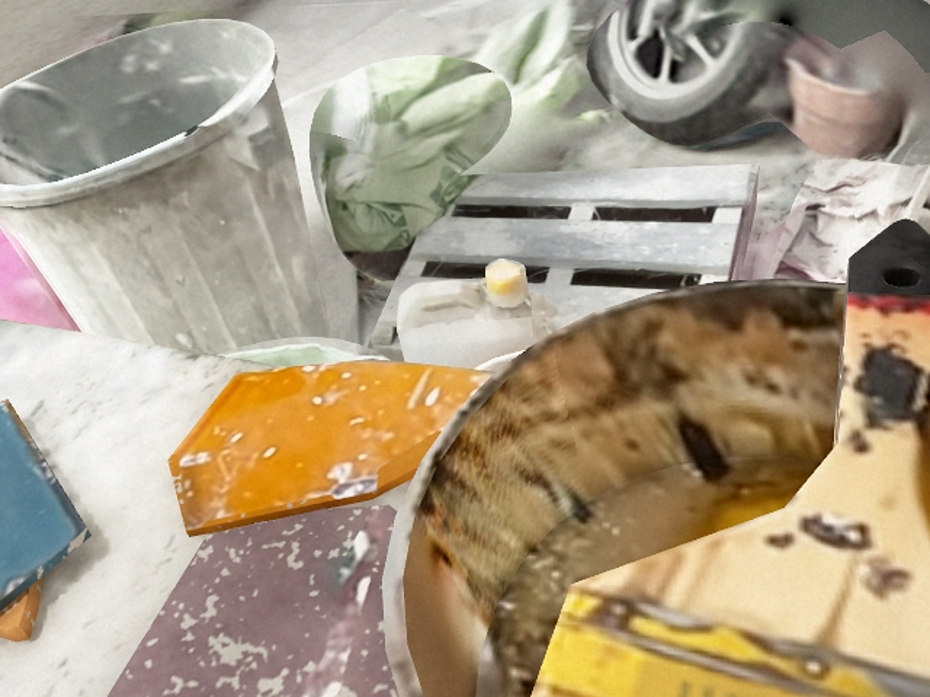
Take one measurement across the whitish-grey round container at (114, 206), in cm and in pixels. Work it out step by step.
True size ≈ 42.3 cm
Edge pixels: (1, 229), (297, 171)
Size in the image = √((297 - 1)² + (229 - 171)²) = 302 px
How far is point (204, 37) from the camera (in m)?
1.502
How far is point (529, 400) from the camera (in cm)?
27.9
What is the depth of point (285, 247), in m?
1.397
